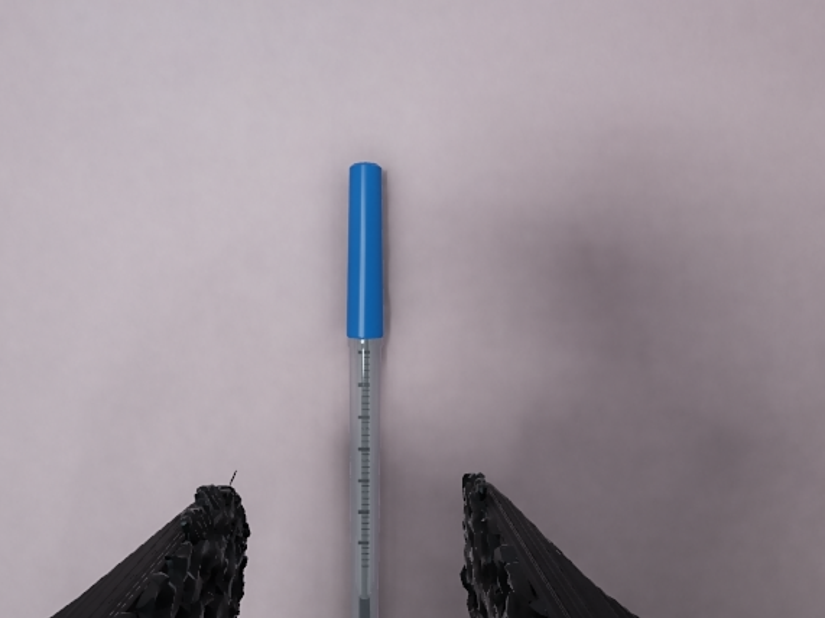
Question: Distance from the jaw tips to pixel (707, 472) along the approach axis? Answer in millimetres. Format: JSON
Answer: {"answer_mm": 39}

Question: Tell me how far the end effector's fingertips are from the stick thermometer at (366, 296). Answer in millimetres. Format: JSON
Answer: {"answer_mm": 53}

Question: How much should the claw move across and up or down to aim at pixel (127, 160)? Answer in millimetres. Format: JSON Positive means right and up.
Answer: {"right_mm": -55, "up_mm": 45}

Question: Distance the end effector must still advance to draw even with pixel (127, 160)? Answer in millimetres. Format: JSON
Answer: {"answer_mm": 70}

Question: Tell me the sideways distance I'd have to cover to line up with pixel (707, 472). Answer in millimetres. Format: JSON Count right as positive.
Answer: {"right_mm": 90}

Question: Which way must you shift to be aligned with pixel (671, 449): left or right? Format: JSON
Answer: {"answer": "right"}

